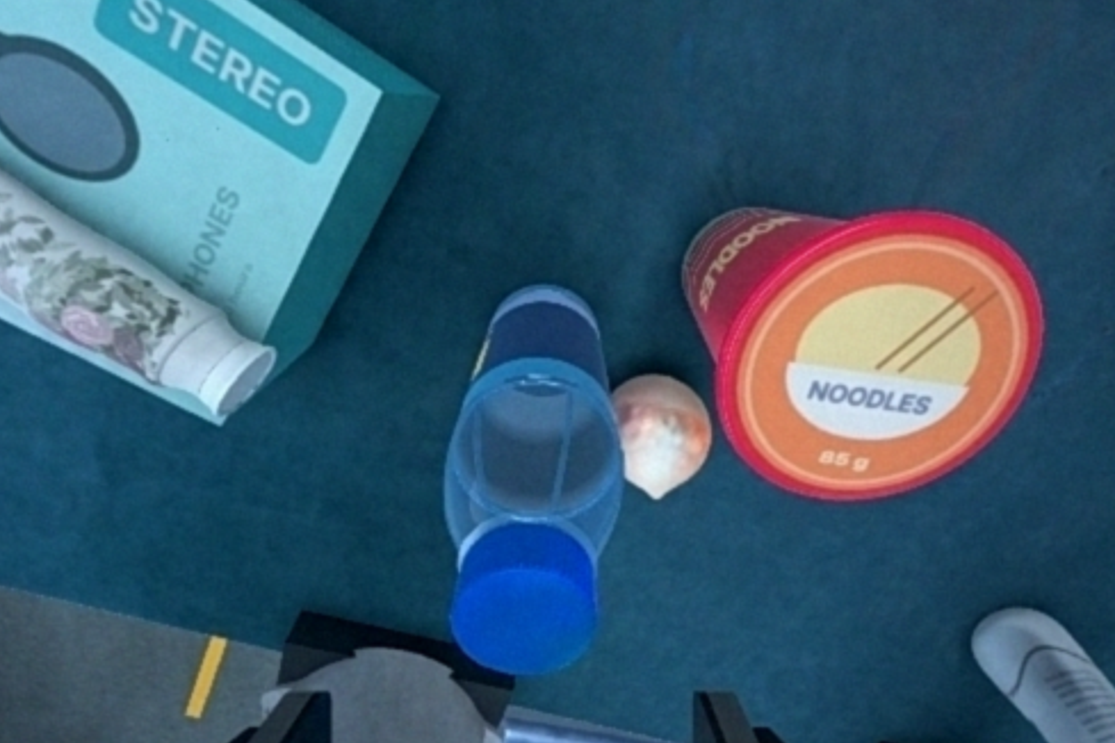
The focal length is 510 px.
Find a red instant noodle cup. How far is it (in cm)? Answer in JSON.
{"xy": [833, 397], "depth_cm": 17.8}
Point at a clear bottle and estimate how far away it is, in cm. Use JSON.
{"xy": [518, 447], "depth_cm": 15.4}
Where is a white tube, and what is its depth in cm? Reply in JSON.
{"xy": [181, 352], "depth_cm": 17.7}
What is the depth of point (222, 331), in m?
0.188
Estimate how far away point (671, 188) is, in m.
0.277
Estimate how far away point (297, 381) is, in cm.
31.8
